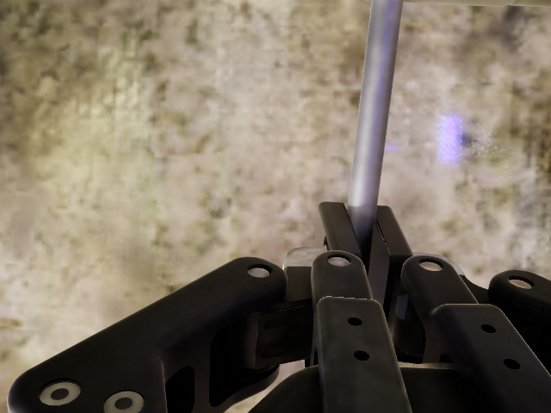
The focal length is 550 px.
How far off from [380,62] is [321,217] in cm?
4.5

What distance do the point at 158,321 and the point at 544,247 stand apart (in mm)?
155

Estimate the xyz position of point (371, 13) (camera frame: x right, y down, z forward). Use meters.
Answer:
(0.025, -0.051, 0.145)

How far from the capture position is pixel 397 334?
0.127 m

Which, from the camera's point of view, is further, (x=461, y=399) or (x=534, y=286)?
(x=534, y=286)

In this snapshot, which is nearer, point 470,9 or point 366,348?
point 366,348

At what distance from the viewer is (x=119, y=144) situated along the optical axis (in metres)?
0.207

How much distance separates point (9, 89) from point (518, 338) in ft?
0.647

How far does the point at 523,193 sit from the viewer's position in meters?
0.198

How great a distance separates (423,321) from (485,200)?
0.345 ft

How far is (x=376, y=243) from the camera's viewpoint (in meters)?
0.147

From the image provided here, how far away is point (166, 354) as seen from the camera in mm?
91

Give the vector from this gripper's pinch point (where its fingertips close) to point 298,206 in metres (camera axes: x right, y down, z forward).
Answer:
(-0.015, -0.008, 0.035)

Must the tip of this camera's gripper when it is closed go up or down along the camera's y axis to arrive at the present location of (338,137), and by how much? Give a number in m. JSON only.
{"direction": "up", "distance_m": 0.034}

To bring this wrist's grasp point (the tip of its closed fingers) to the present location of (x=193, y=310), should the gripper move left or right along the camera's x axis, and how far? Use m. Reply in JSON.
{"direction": "left", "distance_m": 0.038}

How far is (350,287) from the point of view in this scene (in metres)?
0.110

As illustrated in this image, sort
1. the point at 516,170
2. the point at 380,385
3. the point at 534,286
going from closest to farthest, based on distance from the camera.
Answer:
the point at 380,385
the point at 534,286
the point at 516,170

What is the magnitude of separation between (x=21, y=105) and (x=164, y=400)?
16.7 cm

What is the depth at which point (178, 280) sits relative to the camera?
206 mm

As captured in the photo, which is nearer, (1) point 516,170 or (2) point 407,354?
(2) point 407,354

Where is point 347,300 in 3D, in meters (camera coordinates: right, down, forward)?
(0.013, 0.017, 0.098)

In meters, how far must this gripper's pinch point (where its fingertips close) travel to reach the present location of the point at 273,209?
0.043

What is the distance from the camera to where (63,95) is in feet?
0.683

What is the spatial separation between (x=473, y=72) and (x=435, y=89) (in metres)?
0.015

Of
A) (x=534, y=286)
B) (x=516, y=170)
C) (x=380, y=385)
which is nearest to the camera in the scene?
(x=380, y=385)

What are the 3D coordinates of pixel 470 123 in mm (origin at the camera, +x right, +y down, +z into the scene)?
(71, -30, 199)

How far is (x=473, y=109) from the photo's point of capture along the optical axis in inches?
7.83
